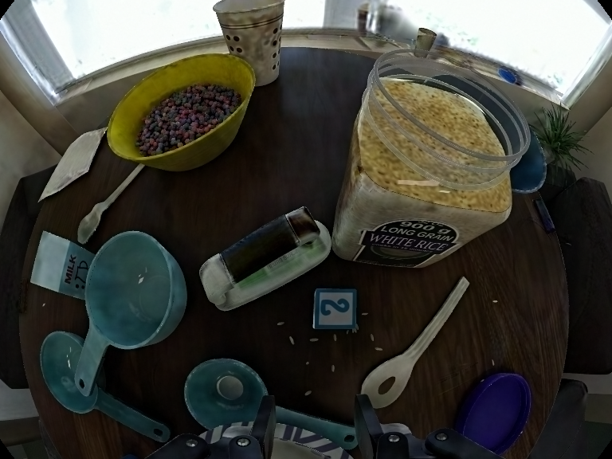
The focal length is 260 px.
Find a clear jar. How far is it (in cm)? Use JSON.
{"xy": [399, 159], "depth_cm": 10.9}
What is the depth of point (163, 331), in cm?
15.1
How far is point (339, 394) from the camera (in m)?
0.18
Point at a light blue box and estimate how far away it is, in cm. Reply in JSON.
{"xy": [67, 276], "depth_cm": 16.4}
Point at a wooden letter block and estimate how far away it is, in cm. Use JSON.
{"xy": [339, 314], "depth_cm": 17.4}
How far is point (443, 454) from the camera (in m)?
0.06
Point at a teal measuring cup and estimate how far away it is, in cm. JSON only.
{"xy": [59, 351], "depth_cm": 15.5}
